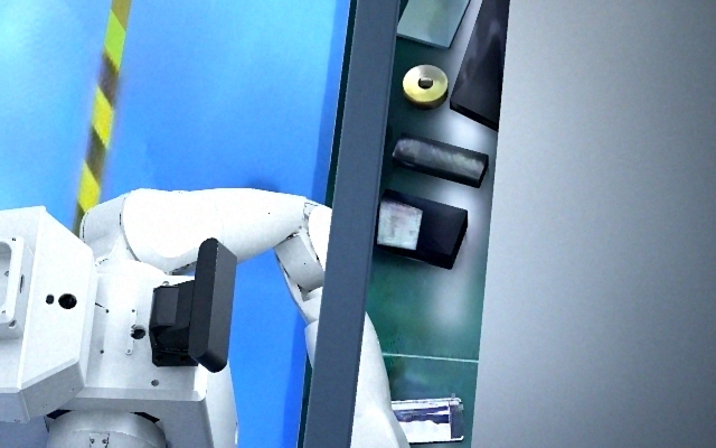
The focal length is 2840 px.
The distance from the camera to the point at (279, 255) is 4.20 m.
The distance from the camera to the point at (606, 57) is 4.02 m.
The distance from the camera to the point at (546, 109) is 3.98 m.
